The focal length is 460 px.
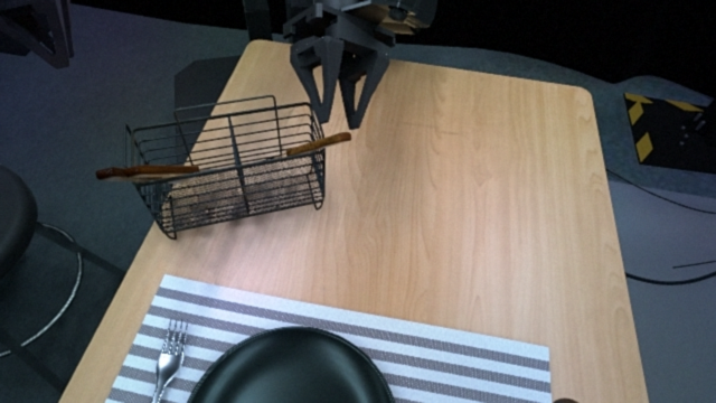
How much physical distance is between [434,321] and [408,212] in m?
0.154

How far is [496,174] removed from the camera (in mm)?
666

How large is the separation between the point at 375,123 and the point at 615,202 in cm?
109.5

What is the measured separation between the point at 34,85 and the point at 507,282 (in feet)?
5.954

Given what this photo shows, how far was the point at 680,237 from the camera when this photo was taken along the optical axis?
1391 mm

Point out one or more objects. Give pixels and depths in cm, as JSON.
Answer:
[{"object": "fork", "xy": [165, 372], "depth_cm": 47.7}, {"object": "black wire utensil basket", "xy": [238, 169], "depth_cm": 49.5}, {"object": "brown handled utensil", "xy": [178, 171], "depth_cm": 46.8}, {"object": "stool", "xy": [18, 206], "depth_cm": 85.2}]

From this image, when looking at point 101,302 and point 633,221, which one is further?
point 633,221

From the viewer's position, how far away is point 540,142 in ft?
2.319

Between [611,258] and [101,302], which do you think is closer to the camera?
[611,258]

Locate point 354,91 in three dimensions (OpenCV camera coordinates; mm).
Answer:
(-4, -121, 503)

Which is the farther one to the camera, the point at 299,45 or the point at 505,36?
the point at 505,36

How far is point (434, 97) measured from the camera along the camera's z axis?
75.6cm

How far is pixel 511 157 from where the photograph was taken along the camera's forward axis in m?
0.686

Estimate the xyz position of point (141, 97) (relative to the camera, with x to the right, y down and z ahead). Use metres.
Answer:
(-0.774, -0.370, 1.646)

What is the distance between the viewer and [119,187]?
141.2cm

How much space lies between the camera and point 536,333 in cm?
52.8

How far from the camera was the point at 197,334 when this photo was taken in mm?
506

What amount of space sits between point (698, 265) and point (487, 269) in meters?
1.131
